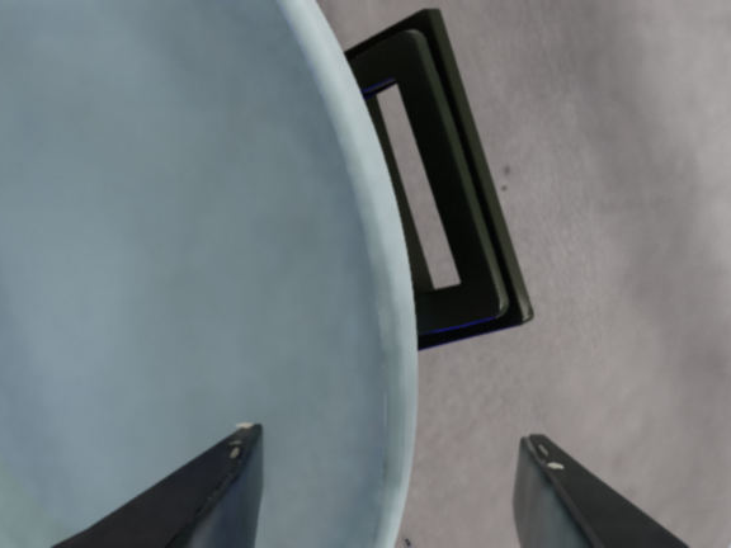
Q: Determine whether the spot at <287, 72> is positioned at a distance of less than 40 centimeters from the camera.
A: Yes
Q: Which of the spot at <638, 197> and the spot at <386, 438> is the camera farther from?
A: The spot at <638, 197>
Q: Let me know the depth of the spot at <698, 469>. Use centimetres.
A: 50.7 centimeters
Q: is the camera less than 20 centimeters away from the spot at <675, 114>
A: No
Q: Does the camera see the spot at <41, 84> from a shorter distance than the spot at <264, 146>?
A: No
